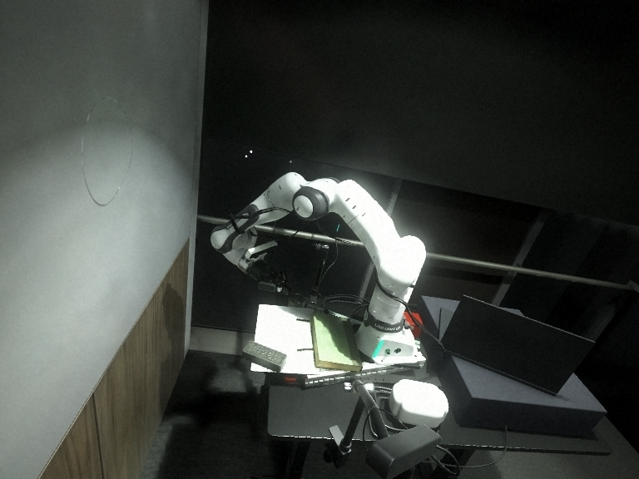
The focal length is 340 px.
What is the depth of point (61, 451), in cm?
79.2
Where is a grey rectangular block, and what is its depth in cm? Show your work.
Pixel: (263, 358)
Opposite edges: (243, 348), (284, 364)
Size in the image = √((284 − 243)² + (364 − 348)²) = 44 px
True size ≈ 13.0 cm
Depth = focal length × true size / size in the image = 340 × 13.0 / 44 = 100.5 cm
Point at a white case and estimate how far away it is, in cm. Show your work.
Pixel: (416, 402)
Opposite edges: (389, 397), (448, 409)
Size in the image = √((448 − 389)² + (409 − 397)²) = 60 px
True size ≈ 16.1 cm
Depth = focal length × true size / size in the image = 340 × 16.1 / 60 = 91.2 cm
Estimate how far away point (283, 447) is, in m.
1.69
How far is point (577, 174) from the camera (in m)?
1.88
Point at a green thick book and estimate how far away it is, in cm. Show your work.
Pixel: (329, 344)
Opposite edges: (312, 344), (355, 340)
Size in the image = √((355 − 312)² + (344 − 340)²) = 43 px
True size ≈ 14.7 cm
Depth = focal length × true size / size in the image = 340 × 14.7 / 43 = 116.2 cm
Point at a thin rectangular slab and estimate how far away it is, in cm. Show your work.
Pixel: (274, 327)
Opposite edges: (254, 338), (311, 341)
Size in the image = √((311 − 254)² + (341 − 338)²) = 57 px
True size ≈ 18.5 cm
Depth = focal length × true size / size in the image = 340 × 18.5 / 57 = 110.4 cm
